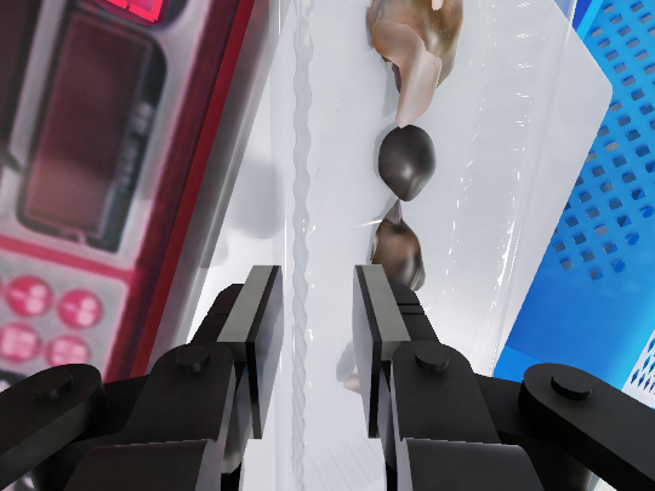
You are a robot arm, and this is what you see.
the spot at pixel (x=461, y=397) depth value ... 0.056 m
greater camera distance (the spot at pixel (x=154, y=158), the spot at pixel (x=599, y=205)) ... the spot at pixel (x=599, y=205)
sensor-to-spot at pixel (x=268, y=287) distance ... 0.089 m
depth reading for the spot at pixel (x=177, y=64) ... 0.137 m
